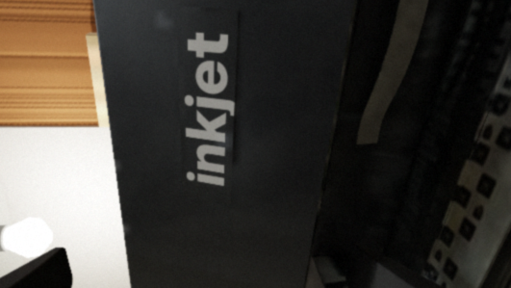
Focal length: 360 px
Q: What's the planar correction from the current tool axis to point (475,84)?
A: Right 120 millimetres, up 38 millimetres.
Q: To line the hand up with point (403,110), how far left or right, and how far up or down?
A: Right 104 millimetres, up 17 millimetres.
Q: What is the forward (approach-axis) distance from the jaw tips to point (403,110)?
A: 95 millimetres.
Q: How much reach is still needed along the approach axis to get level with point (475,84)?
A: 68 millimetres.
